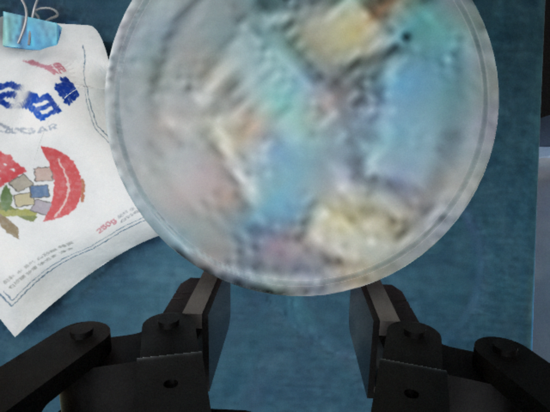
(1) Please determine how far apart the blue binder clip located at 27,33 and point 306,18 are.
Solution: 21.0 cm
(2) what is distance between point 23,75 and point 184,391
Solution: 24.7 cm
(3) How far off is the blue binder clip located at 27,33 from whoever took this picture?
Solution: 26.8 cm
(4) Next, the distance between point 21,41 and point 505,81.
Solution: 29.0 cm
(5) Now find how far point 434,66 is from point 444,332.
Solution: 21.7 cm
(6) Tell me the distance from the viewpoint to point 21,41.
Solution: 26.9 cm
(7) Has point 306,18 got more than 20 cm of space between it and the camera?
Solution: No
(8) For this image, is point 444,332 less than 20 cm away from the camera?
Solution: No
